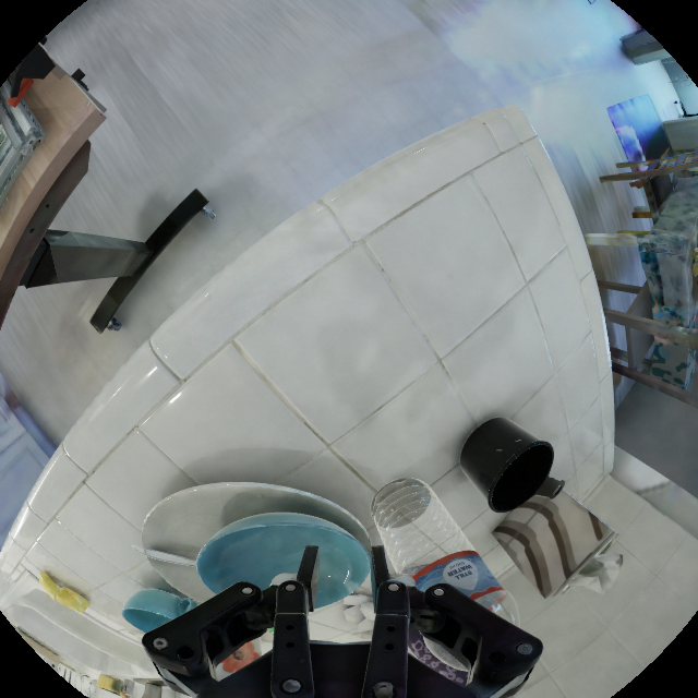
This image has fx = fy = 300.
depth of the striped tissue box at pixel (564,525) Its depth is about 24.7 centimetres.
Next, the distance between the surface at (63,207) and the striped tissue box at pixel (564,525). The distance is about 173.0 centimetres.
What's the range from the camera to the black container at pixel (513,480)? Around 25.2 centimetres.
What's the depth of the surface at (307,87) in this frame? 86.5 centimetres, roughly.
what is distance of the surface at (353,135) to the camera It's roughly 96.3 centimetres from the lens.
